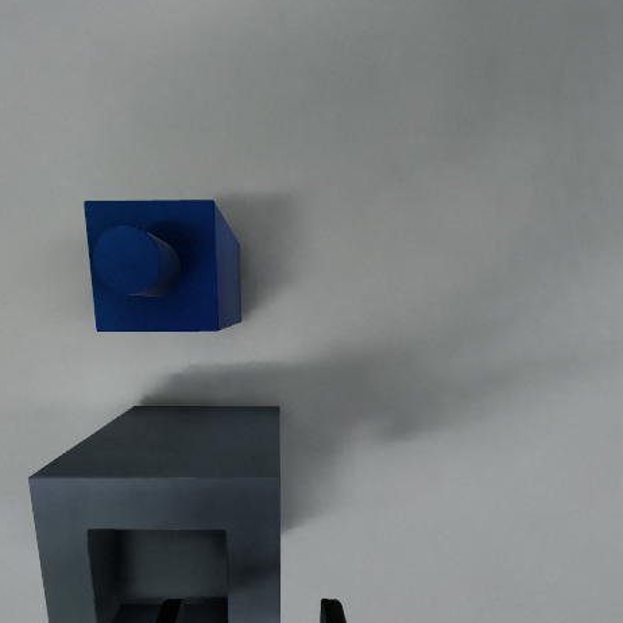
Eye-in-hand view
Euclidean distance, fingertips → the grey hollow block located at <159, 503>?
A. 88 mm
B. 50 mm
B.
Which one is the hand closer to, pixel <468, 231> or pixel <84, 16>?
A. pixel <84, 16>
B. pixel <468, 231>
B.
